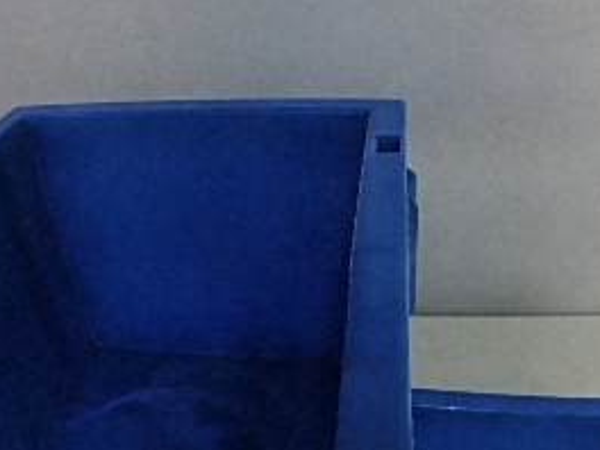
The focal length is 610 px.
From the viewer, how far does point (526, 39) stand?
351 millimetres

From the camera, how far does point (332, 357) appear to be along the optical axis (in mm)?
253

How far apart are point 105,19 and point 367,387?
338mm

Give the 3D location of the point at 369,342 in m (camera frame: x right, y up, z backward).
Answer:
(0.012, -0.020, -0.104)

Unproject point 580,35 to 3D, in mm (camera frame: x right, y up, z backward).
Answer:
(174, 121, -346)

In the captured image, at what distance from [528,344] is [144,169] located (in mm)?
345

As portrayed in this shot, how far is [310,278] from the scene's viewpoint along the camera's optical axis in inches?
9.17

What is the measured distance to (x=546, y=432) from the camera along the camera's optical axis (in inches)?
10.38

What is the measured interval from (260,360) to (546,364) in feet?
0.880

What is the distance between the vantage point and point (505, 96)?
37.4 centimetres

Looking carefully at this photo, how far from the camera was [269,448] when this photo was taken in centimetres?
21.7

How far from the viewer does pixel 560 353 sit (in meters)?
0.436

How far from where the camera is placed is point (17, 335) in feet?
0.681

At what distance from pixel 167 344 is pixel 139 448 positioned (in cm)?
5.4

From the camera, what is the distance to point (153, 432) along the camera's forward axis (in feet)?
0.741

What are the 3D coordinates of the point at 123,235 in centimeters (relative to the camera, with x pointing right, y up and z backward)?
(-6.9, -0.4, -23.4)

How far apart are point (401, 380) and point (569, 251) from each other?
39.3 cm

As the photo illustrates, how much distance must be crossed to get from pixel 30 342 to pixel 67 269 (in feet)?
0.129
